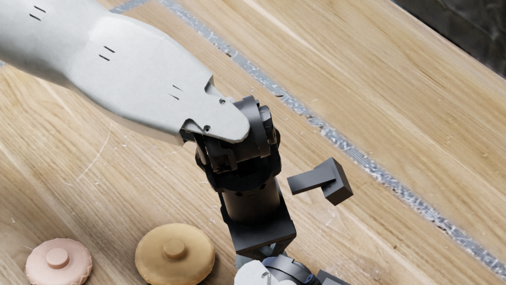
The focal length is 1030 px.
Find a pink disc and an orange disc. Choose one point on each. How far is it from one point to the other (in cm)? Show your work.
Pink disc: at (73, 263), depth ≈ 119.6 cm
Orange disc: at (170, 247), depth ≈ 120.1 cm
Gap in the image plane ≈ 11.3 cm
Depth gap = 120.1 - 119.6 = 0.5 cm
Straight-line distance = √(gap in the image plane² + depth gap²) = √(11.3² + 0.5²) = 11.3 cm
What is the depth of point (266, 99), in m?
1.422
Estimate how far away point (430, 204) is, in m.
1.287
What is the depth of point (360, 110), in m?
1.407
